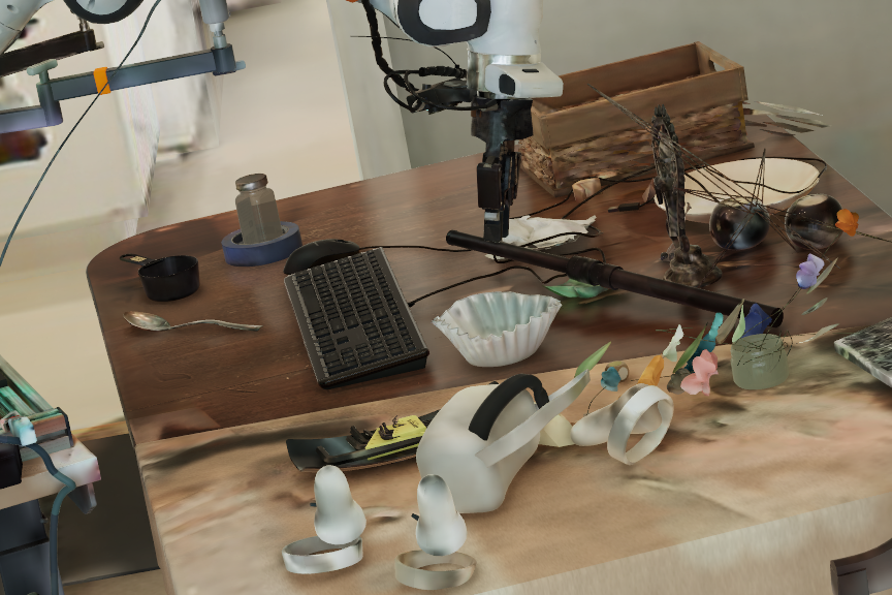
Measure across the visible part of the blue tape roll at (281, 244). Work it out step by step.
True size ≈ 10.8 cm
Opposite edges: (224, 252), (301, 237)
Size in the image = sqrt((301 - 224)^2 + (252 - 237)^2) = 78 px
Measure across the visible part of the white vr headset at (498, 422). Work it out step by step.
True size ≈ 10.7 cm
Opposite edges: (456, 392), (535, 449)
Size in the image = sqrt((535 - 456)^2 + (449 - 392)^2) = 97 px
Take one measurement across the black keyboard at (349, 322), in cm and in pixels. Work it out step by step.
True size ≈ 15.6 cm
Opposite edges: (302, 337), (414, 303)
Size in the image = sqrt((414 - 302)^2 + (337 - 303)^2) = 117 px
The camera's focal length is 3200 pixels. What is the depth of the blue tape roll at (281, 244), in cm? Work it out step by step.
Depth = focal length * true size / size in the image = 3200 * 10.8 / 78 = 443.1 cm
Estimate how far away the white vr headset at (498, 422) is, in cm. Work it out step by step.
Depth = focal length * true size / size in the image = 3200 * 10.7 / 97 = 353.0 cm
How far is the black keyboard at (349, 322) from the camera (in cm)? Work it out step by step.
Depth = focal length * true size / size in the image = 3200 * 15.6 / 117 = 426.7 cm
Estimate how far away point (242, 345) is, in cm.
408.6
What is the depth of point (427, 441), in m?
3.405
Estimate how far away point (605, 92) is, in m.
4.615
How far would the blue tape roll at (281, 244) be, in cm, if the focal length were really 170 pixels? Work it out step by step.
Depth = focal length * true size / size in the image = 170 * 10.8 / 78 = 23.5 cm
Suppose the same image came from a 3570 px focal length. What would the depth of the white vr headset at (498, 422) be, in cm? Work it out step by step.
Depth = focal length * true size / size in the image = 3570 * 10.7 / 97 = 393.8 cm
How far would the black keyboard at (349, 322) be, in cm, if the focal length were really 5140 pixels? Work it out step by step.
Depth = focal length * true size / size in the image = 5140 * 15.6 / 117 = 685.3 cm
